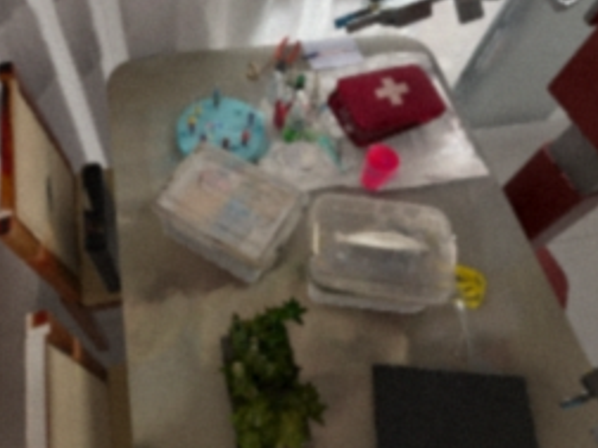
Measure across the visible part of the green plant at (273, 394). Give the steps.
Physical size ≈ 20.1 cm
Edge pixels: (257, 311), (284, 447)
Size in pixels = sqrt((284 - 257)^2 + (447 - 311)^2) = 139 px
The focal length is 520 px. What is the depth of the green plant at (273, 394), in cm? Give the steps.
Distance from the camera = focal length * physical size / size in pixels = 520 * 20.1 / 139 = 75.2 cm
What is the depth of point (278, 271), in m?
0.976
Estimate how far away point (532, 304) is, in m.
0.989
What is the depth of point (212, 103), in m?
1.140
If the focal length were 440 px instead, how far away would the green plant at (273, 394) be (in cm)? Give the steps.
Distance from the camera = focal length * physical size / size in pixels = 440 * 20.1 / 139 = 63.6 cm
